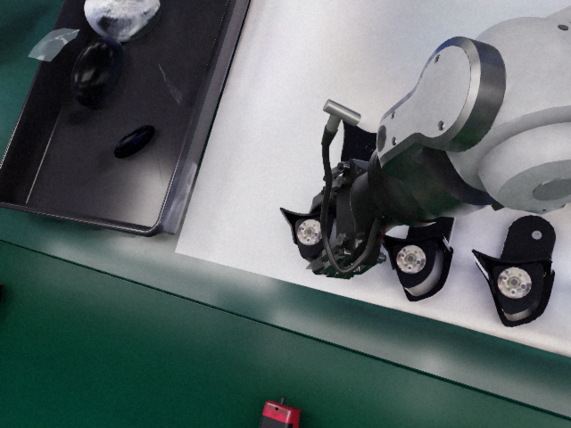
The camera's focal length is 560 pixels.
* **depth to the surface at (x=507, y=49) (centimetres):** 27.7
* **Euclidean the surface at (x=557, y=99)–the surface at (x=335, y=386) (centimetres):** 40.6
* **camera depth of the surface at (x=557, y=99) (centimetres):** 26.1
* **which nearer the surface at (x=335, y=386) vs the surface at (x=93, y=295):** surface at (x=335, y=386)
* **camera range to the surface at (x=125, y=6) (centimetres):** 79.2
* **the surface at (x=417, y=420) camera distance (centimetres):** 54.3
